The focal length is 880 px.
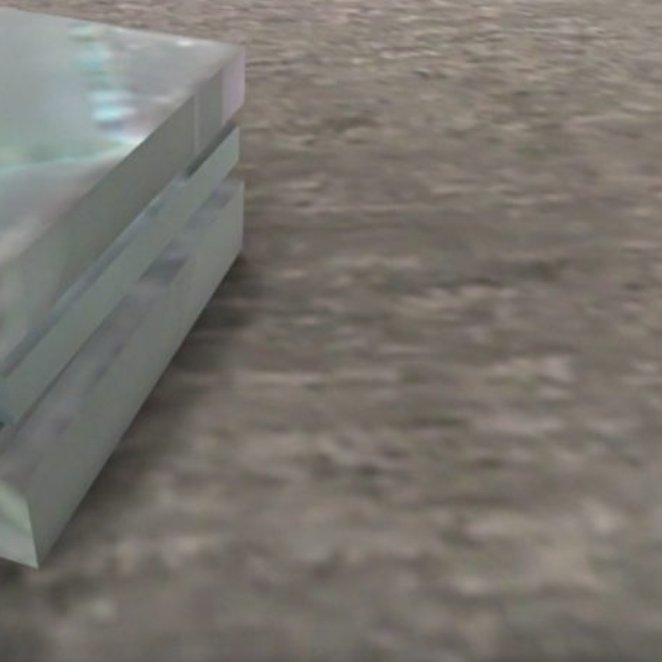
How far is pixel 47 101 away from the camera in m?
0.106

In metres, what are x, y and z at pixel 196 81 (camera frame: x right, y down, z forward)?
(-0.018, -0.033, 0.115)

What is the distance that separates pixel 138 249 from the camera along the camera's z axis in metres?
0.101

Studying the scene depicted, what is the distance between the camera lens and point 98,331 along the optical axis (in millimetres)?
99

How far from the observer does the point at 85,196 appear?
0.088m

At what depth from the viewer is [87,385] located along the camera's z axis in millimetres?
92

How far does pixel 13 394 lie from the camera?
8.0cm

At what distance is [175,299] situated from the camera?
0.112 m

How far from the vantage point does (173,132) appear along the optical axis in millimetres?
108

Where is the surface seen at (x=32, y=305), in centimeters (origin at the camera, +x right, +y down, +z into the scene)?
(-2.9, -0.3, 8.3)

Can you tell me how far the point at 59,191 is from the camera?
8.8cm
